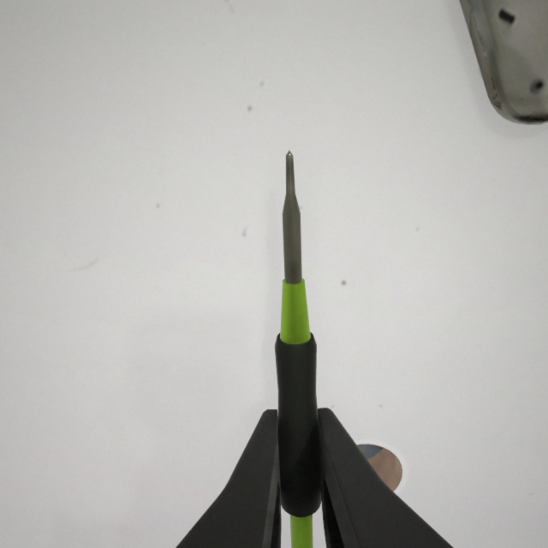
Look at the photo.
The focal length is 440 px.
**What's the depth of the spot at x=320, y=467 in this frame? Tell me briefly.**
10.2 cm.

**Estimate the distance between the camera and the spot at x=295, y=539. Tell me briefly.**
The camera is 11.2 cm from the spot at x=295, y=539.

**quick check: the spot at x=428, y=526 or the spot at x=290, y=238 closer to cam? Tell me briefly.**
The spot at x=428, y=526, by the look of it.

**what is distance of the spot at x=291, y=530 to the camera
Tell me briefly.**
Its depth is about 11.3 cm.

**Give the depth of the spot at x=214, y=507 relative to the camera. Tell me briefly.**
It's roughly 6.7 cm from the lens.

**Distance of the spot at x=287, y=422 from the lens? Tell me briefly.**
It's about 9.8 cm away.

